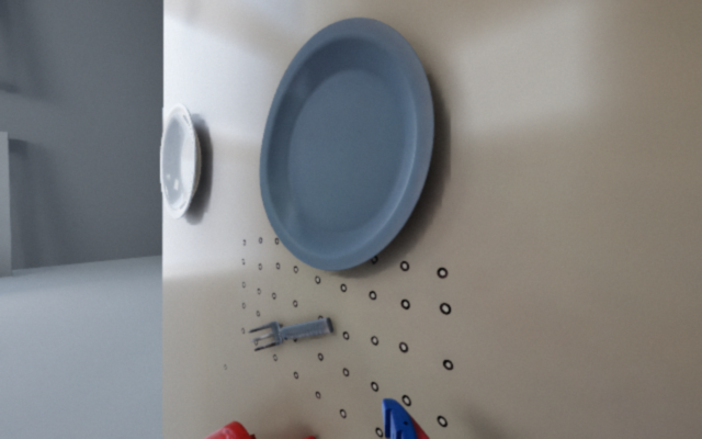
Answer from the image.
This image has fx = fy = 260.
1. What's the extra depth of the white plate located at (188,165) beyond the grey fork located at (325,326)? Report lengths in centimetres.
Approximately 20.8 centimetres.
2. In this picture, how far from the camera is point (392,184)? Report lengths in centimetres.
Approximately 16.1 centimetres.
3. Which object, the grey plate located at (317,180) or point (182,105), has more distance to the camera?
Point (182,105).
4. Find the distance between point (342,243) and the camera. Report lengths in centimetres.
Approximately 18.4 centimetres.
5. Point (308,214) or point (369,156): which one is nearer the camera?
Point (369,156).
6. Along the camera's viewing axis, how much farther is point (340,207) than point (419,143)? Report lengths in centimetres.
Approximately 5.6 centimetres.
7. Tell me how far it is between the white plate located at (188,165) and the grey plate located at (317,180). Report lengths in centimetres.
Approximately 31.0 centimetres.
